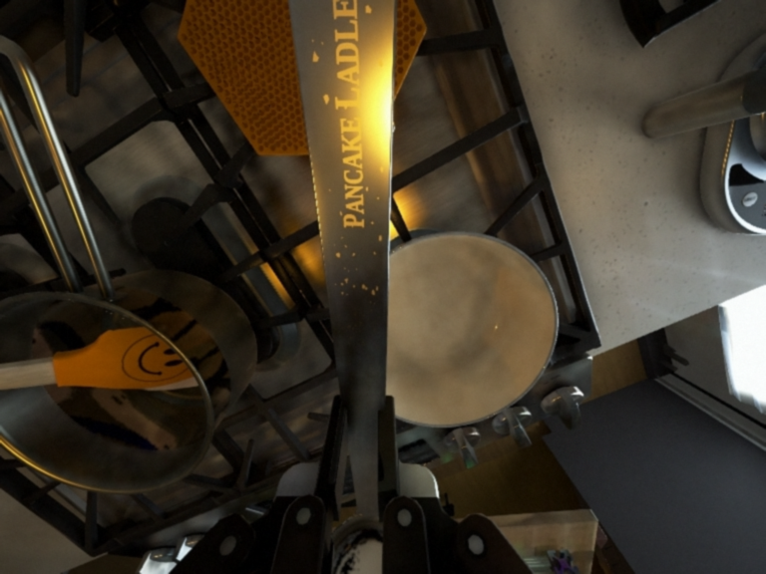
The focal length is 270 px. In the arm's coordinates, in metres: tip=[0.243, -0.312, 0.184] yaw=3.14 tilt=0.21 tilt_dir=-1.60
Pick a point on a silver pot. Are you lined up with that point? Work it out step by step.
Silver pot: at (103, 427)
Spot straight below the gripper: (374, 293)
Gap right in the image ≈ -0.255 m
Gap up in the image ≈ -0.113 m
Image right, in the arm's axes = (cos(yaw), sin(yaw)) = (cos(3.14), sin(3.14)) = (-1.000, 0.002)
Image up, in the arm's axes = (-sin(yaw), cos(yaw)) = (-0.002, -1.000)
Move = gap right × image right + gap up × image up = -0.255 × (-1.000, 0.002) + (-0.113) × (-0.002, -1.000) = (0.255, 0.112) m
Target = tip + move = (0.243, -0.312) + (0.255, 0.112) = (0.498, -0.200) m
Length of the move = √(0.255² + 0.112²) = 0.279 m
Lined up (within 0.02 m)? 0.279 ≥ 0.02, so no
